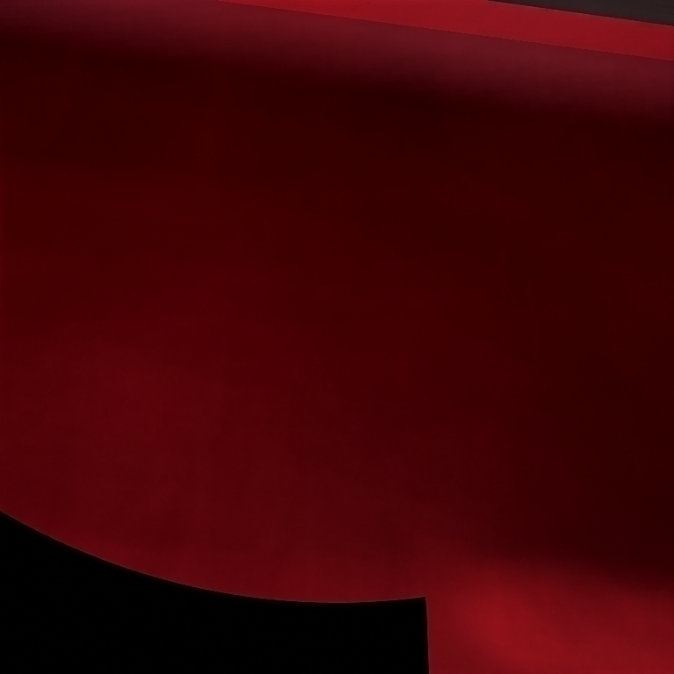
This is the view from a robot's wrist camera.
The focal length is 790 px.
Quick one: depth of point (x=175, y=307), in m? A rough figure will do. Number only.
0.80
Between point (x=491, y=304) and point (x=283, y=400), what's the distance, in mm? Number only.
268
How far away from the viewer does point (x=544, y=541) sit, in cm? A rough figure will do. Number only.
70
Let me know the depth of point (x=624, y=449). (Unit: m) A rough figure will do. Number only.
0.78
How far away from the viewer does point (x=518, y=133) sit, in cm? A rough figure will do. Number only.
107
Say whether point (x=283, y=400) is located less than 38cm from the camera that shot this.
Nope
